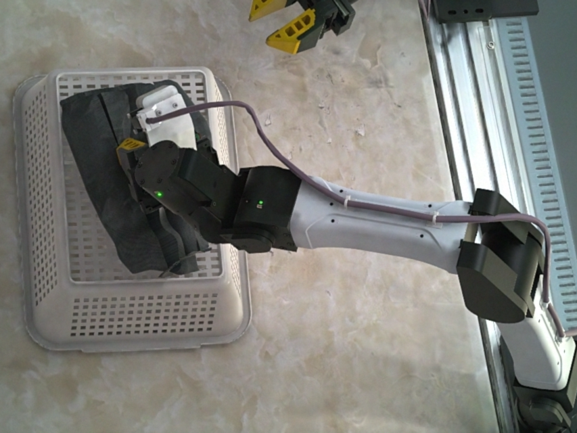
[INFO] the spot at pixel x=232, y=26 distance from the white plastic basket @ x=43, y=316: 46 cm
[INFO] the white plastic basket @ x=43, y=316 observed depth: 246 cm
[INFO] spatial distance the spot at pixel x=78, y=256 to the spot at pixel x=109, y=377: 15 cm
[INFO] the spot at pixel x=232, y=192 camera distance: 223 cm
